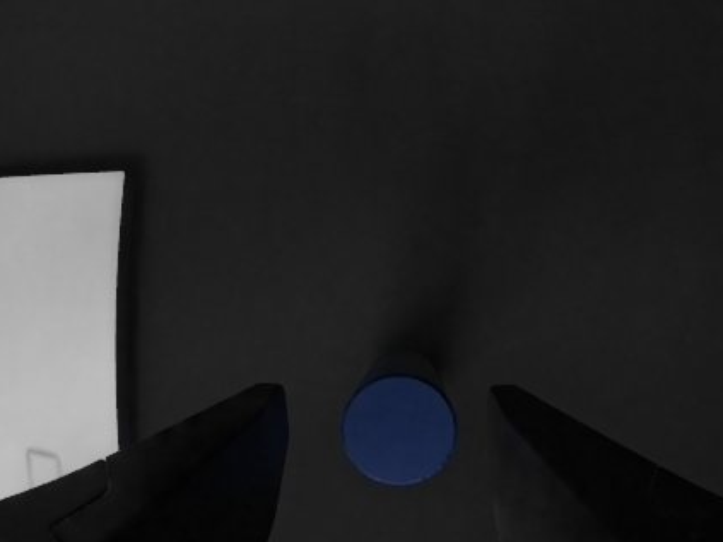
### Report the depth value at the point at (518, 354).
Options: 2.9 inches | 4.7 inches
4.7 inches

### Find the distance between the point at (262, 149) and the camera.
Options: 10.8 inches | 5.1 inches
5.1 inches

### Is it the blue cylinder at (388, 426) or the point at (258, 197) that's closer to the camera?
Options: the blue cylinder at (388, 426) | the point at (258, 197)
the blue cylinder at (388, 426)

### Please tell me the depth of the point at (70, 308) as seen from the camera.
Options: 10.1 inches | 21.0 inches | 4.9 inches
4.9 inches

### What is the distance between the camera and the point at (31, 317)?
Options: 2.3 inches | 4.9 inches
4.9 inches

